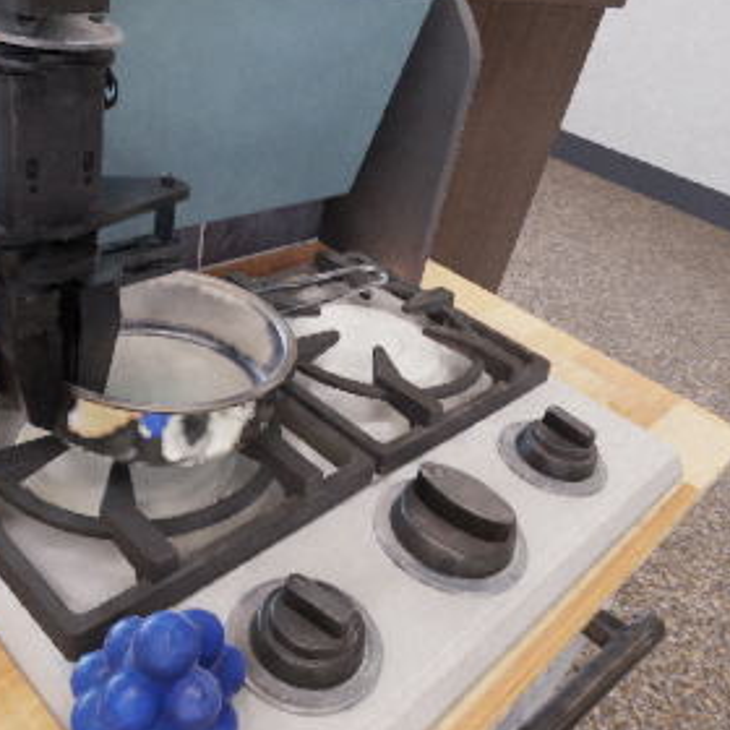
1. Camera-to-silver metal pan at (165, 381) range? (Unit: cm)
28.4 centimetres
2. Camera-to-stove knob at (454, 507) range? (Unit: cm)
26.3 centimetres
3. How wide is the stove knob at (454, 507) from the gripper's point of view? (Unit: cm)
4.5 centimetres
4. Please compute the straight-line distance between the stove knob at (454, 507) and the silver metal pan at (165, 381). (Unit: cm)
11.6 centimetres
